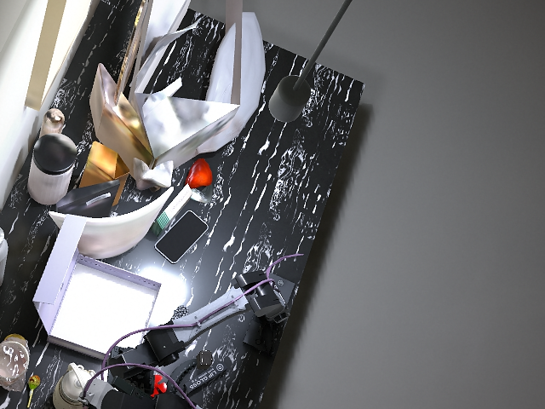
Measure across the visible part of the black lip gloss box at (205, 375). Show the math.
True size ~ 12.0 cm
Edge pixels: (185, 389), (224, 364)
Size in the image = sqrt((224 - 185)**2 + (389 - 364)**2) = 46 px
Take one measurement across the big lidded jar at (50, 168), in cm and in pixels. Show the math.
True size ~ 10.2 cm
Edge pixels: (30, 164), (71, 173)
Size in the image = sqrt((71 - 30)**2 + (173 - 164)**2) = 42 px
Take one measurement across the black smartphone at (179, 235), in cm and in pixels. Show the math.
True size ~ 7.5 cm
Edge pixels: (171, 227), (191, 246)
Size in the image = sqrt((191 - 171)**2 + (246 - 227)**2) = 28 px
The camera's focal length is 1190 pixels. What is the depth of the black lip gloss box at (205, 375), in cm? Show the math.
Distance = focal length * true size / size in the image = 1190 * 12.0 / 46 = 310.4 cm
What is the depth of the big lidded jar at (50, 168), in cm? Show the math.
Distance = focal length * true size / size in the image = 1190 * 10.2 / 42 = 289.0 cm
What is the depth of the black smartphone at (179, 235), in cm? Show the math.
Distance = focal length * true size / size in the image = 1190 * 7.5 / 28 = 318.8 cm
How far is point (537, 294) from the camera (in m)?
3.88
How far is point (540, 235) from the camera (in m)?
3.97
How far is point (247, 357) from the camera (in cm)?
307.5
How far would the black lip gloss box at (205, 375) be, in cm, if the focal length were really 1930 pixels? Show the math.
Distance = focal length * true size / size in the image = 1930 * 12.0 / 46 = 503.5 cm
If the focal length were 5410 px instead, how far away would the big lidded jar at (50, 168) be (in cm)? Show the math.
Distance = focal length * true size / size in the image = 5410 * 10.2 / 42 = 1313.9 cm
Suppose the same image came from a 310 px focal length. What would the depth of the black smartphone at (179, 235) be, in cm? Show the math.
Distance = focal length * true size / size in the image = 310 * 7.5 / 28 = 83.0 cm
